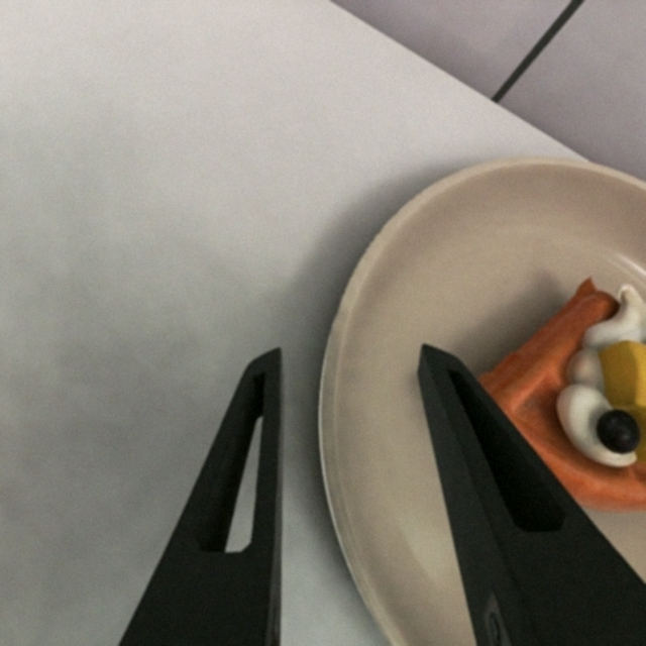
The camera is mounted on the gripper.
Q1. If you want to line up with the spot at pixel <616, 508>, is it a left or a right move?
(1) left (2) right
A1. 2

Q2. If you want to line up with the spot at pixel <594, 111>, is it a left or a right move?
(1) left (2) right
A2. 2

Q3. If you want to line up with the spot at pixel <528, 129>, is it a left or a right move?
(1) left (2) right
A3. 2

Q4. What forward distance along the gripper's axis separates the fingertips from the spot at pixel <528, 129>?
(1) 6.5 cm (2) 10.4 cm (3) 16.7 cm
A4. 3

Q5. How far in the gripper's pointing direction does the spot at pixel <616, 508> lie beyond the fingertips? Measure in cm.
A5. 1.1 cm

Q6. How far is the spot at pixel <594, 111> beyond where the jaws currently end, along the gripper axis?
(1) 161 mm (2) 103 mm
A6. 1

